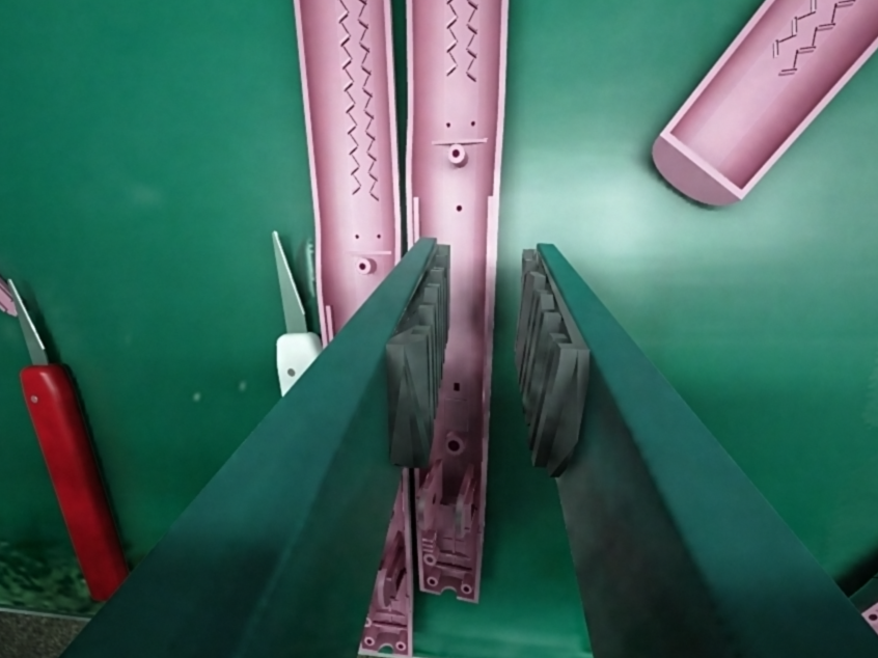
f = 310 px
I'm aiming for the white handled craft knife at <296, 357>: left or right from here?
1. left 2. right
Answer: 1.
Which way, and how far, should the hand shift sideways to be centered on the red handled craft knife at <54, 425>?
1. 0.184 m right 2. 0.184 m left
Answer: 2.
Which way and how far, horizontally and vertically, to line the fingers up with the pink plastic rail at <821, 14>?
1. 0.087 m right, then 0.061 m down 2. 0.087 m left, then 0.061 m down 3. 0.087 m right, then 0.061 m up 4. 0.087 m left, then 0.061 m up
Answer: 3.
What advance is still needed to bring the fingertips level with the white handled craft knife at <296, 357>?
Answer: 0.017 m.
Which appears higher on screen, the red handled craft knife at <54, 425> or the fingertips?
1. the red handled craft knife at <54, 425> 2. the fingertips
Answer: 2.
